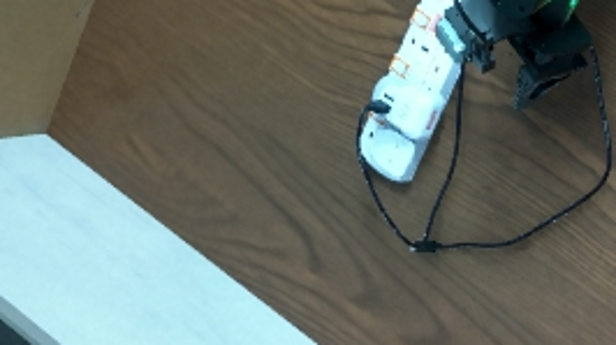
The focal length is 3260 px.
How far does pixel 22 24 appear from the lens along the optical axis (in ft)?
11.240

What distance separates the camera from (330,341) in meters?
3.349

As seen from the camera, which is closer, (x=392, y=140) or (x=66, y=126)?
(x=392, y=140)

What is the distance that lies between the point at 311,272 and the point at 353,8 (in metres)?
0.276

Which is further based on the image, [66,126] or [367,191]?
[66,126]

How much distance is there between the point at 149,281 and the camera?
10.901ft

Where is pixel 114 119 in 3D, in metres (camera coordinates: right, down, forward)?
(-0.207, -0.057, 3.505)

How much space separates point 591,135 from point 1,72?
0.664m

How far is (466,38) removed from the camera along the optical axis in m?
2.912

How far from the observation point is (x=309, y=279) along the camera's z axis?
3.361 metres

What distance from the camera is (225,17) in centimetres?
341.1

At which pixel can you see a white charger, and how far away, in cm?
[406,100], 321.1 cm

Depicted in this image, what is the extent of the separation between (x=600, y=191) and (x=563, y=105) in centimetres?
9.3

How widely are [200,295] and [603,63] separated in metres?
0.500

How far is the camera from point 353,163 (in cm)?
332.3

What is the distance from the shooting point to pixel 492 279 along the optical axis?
10.596ft

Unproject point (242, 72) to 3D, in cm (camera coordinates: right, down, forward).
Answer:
(-6.9, -10.4, 340.2)
